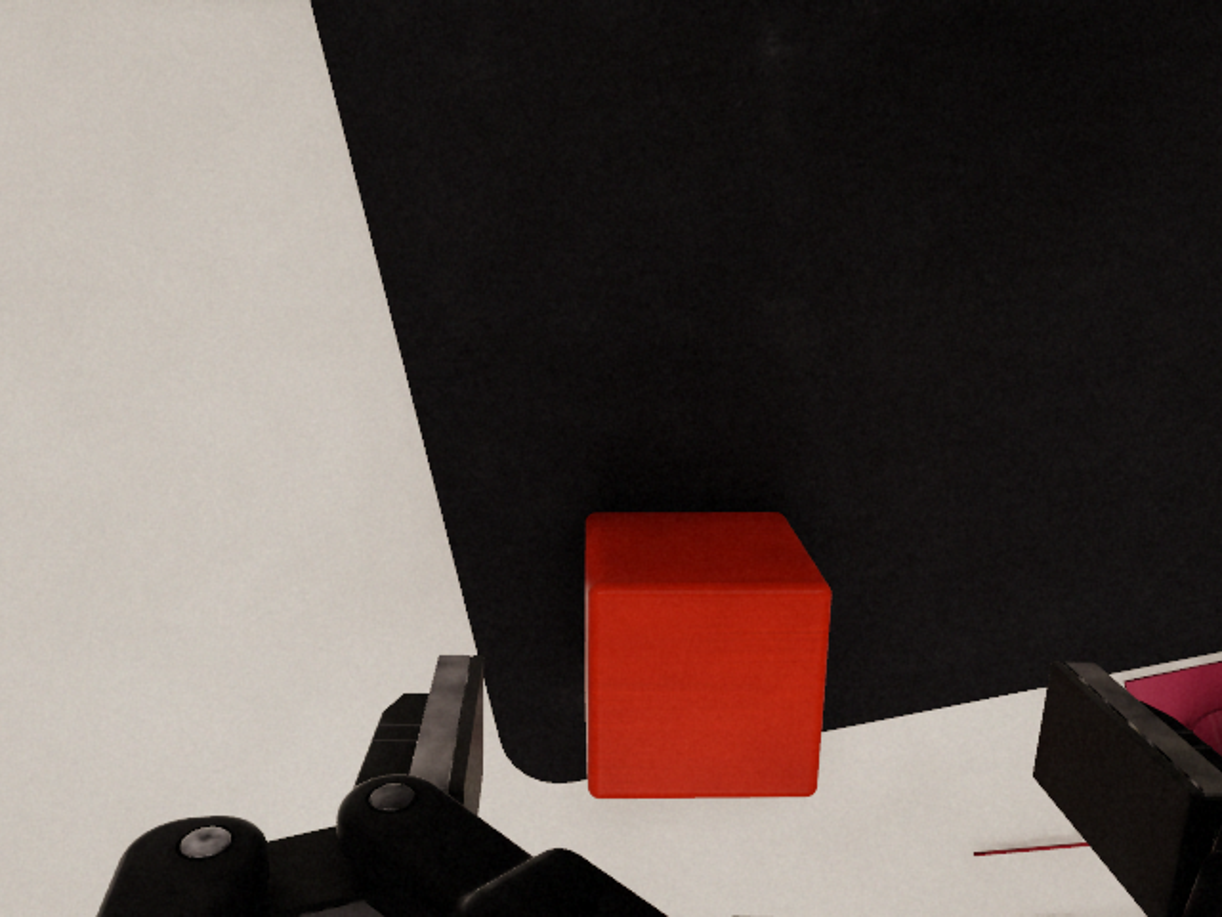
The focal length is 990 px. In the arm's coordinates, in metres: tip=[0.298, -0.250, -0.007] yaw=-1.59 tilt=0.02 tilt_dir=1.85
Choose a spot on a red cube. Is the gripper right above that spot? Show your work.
Red cube: pixel (722, 692)
Going straight down, the gripper lands at: (722, 602)
Offset right in the picture ≈ 0.001 m
Offset up in the picture ≈ -0.020 m
Picture right, in the arm's axes = (cos(yaw), sin(yaw)) = (cos(-1.59), sin(-1.59)) = (-0.019, -1.000)
Picture up, in the arm's axes = (-sin(yaw), cos(yaw)) = (1.000, -0.019)
Move = offset right × picture right + offset up × picture up = 0.001 × (-0.019, -1.000) + (-0.020) × (1.000, -0.019) = (-0.020, -0.001) m
Target = tip + move = (0.298, -0.250) + (-0.020, -0.001) = (0.278, -0.251) m
Distance to move = √((-0.020)² + (-0.001)²) = 0.02002 m
Lined up (within 0.02 m)? 0.02002 ≥ 0.02, so no
